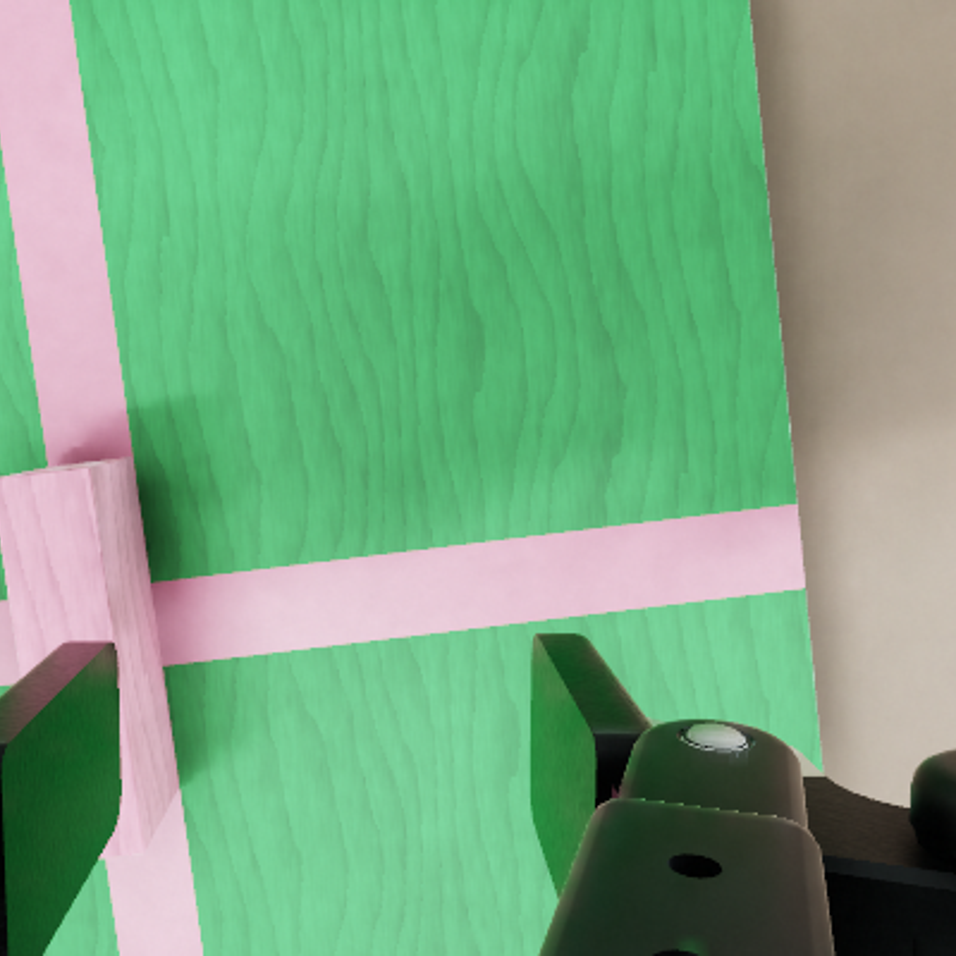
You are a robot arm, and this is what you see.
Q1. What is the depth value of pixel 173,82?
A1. about 17.2 cm

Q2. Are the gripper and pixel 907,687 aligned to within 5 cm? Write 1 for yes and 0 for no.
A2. 0

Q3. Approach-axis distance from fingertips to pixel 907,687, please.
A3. about 7.1 cm

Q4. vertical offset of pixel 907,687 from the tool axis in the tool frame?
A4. down 1.9 cm

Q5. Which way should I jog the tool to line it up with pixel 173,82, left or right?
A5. left

